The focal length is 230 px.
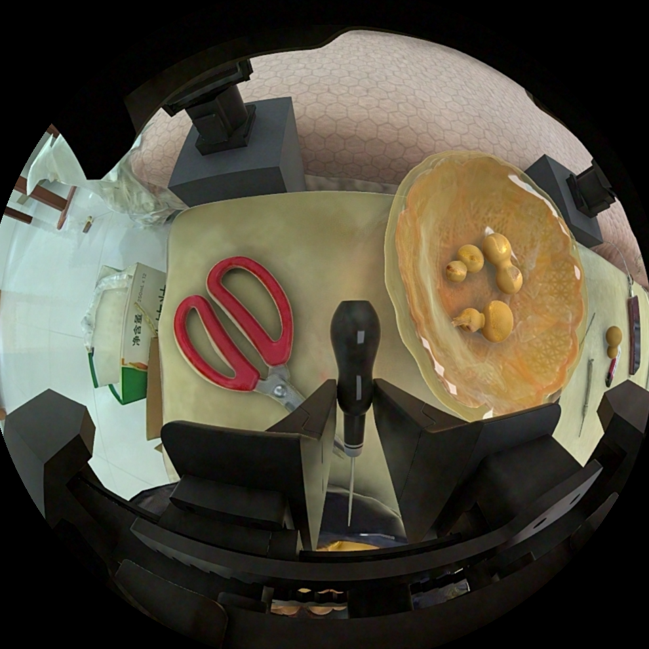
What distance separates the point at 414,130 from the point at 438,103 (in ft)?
0.379

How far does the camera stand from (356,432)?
9.7cm

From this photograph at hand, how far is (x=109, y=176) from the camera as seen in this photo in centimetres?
28.3

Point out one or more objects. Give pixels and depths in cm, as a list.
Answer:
- red handled scissors (248, 382): 17.7 cm
- black handled awl (354, 370): 9.3 cm
- gourd (495, 332): 15.3 cm

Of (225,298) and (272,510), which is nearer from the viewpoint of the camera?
(272,510)

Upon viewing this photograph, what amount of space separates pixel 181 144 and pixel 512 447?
548mm

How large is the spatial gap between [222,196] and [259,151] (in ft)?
0.256

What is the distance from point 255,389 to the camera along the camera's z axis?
0.179m

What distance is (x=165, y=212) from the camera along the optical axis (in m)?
0.554

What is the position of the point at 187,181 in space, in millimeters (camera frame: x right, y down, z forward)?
(-155, -162, 199)

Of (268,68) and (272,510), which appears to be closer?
(272,510)

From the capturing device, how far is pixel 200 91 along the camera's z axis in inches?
4.69

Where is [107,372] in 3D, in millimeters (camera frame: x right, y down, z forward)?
(-515, 114, 380)

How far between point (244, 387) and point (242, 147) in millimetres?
251

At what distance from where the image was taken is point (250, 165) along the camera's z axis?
19.8cm

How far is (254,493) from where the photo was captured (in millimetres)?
35

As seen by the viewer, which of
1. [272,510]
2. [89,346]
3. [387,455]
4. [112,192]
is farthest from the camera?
[112,192]

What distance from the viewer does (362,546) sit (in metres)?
0.119
